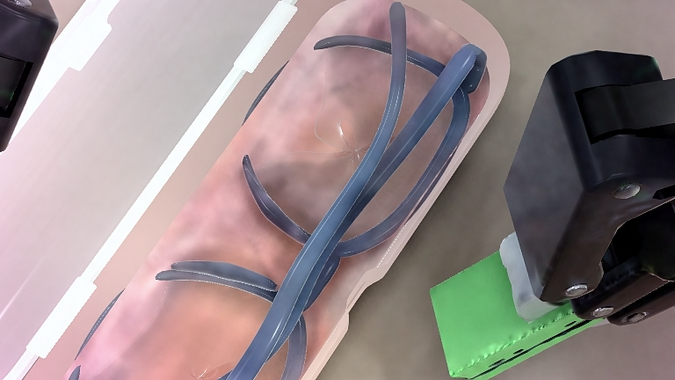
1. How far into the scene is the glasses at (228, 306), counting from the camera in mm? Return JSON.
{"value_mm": 487}
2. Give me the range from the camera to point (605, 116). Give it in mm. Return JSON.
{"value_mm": 359}
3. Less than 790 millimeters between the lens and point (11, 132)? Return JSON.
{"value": true}
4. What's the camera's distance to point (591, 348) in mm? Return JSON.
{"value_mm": 486}
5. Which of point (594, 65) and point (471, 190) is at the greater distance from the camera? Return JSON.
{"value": "point (471, 190)"}
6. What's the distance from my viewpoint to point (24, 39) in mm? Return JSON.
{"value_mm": 336}
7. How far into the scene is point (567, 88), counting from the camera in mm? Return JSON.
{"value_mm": 362}
